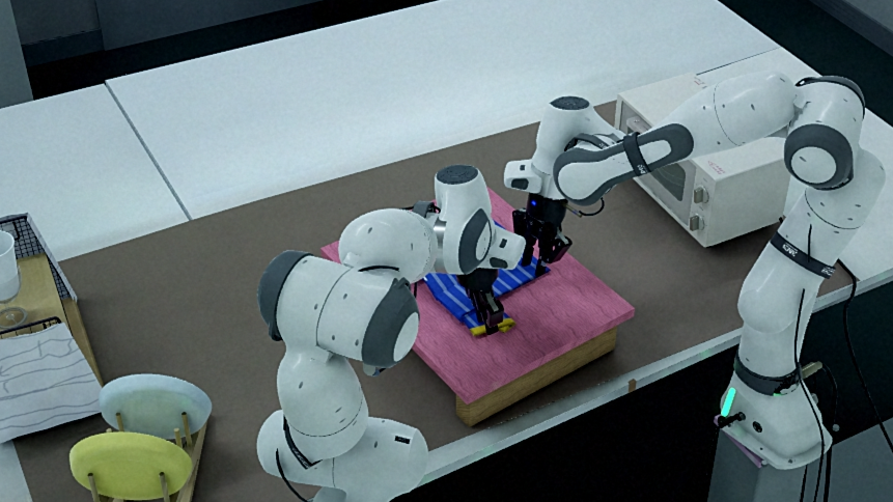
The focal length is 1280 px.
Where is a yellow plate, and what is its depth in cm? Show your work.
Pixel: (141, 457)
Opposite edges: (70, 466), (192, 466)
Span in pixels = 192 - 70 = 122 px
Real span ≈ 17.8 cm
Distance = focal length · real span / span in pixels = 1280 · 17.8 / 122 = 186.8 cm
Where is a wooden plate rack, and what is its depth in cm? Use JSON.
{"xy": [192, 448], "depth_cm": 213.7}
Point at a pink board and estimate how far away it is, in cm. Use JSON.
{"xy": [521, 363], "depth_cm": 224.2}
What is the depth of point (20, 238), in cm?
236.1
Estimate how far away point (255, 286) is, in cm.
254.1
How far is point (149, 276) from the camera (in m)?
2.555
